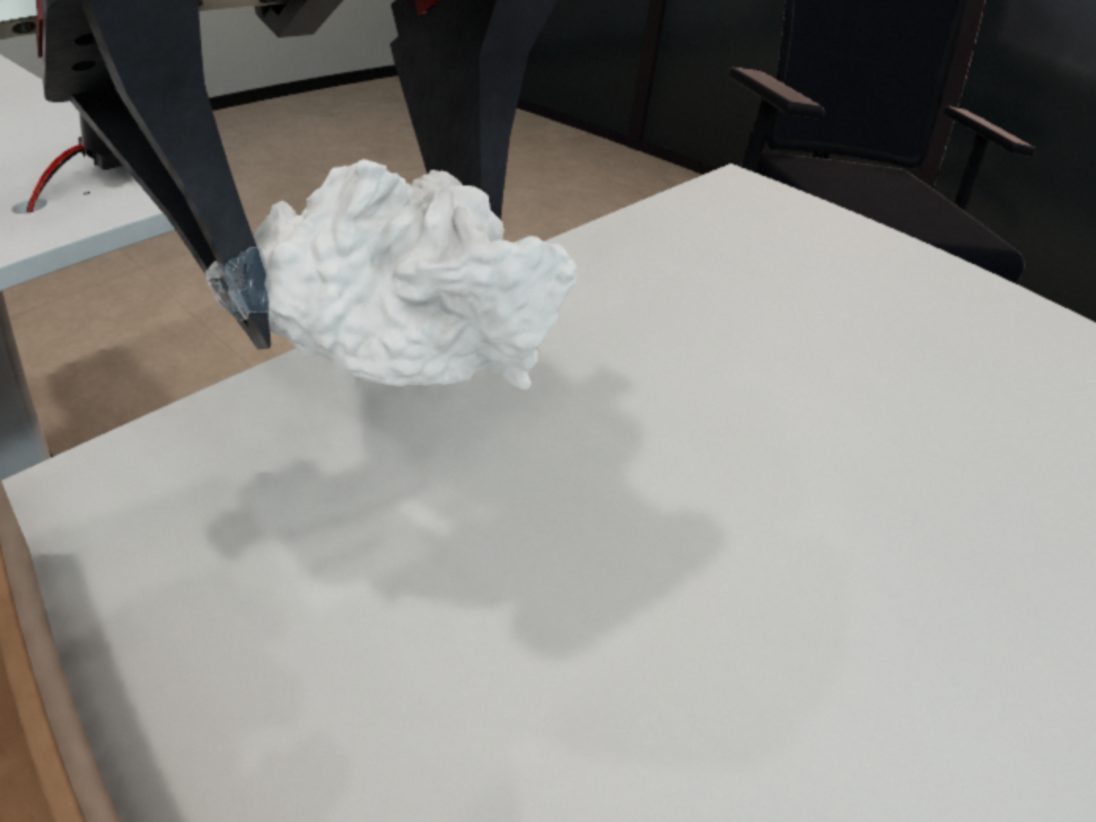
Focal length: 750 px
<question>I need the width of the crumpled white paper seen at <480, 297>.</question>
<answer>7.1 cm.</answer>
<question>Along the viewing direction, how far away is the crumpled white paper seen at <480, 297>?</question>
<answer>15.4 cm.</answer>
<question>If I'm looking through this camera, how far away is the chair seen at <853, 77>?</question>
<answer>149.3 cm.</answer>
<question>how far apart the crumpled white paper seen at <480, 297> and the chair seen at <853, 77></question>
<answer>163.3 cm.</answer>
